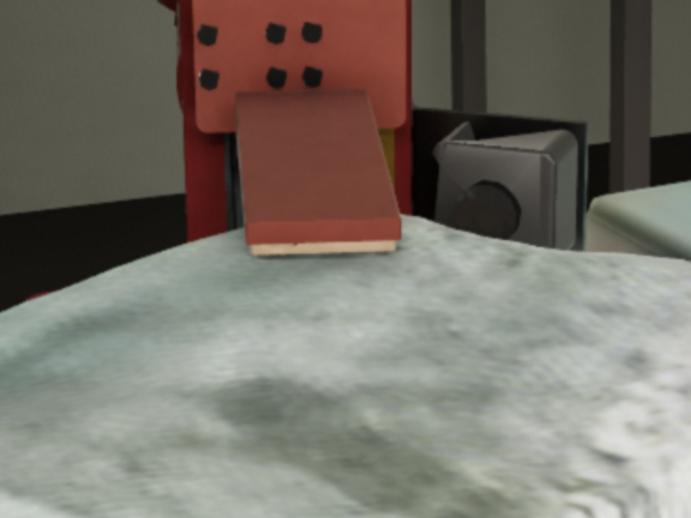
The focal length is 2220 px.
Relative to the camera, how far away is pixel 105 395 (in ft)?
0.96

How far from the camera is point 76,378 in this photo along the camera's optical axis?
302 mm

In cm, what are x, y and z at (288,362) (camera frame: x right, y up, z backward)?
(-0.8, -1.4, -30.4)

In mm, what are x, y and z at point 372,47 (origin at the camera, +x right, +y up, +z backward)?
(5, 38, -396)

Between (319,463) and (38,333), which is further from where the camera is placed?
(38,333)

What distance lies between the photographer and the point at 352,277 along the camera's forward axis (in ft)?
1.09

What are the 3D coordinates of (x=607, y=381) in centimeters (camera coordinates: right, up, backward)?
(3.5, -1.6, -29.7)

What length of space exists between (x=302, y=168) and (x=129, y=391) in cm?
7.4

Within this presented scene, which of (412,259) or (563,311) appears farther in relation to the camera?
(412,259)

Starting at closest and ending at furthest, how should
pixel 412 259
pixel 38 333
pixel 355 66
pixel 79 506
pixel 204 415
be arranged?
pixel 79 506, pixel 204 415, pixel 38 333, pixel 412 259, pixel 355 66

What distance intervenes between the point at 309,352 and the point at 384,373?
0.039 ft

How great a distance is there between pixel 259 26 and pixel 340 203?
62mm

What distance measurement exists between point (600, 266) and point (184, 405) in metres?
0.08

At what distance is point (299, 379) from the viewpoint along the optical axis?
30.0 cm

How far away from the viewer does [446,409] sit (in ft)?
0.95

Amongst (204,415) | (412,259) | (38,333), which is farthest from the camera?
(412,259)

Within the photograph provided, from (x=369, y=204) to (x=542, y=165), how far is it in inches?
2.78

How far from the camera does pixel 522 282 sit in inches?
12.99

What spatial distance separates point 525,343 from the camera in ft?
1.01

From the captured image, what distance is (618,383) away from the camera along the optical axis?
29.6 cm

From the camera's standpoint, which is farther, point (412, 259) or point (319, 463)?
point (412, 259)

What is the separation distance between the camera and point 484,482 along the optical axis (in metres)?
0.27

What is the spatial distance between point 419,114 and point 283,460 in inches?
6.36
